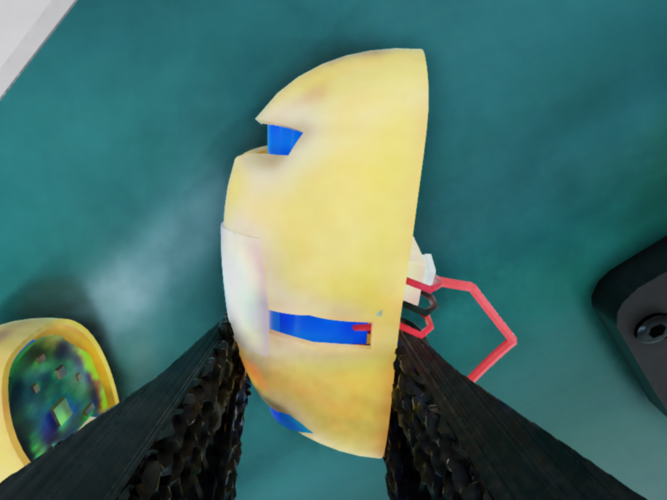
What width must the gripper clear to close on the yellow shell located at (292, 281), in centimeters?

4.0 centimeters

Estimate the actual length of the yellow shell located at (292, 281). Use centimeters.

7.9 centimeters

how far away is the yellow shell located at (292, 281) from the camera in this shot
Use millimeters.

70 millimeters

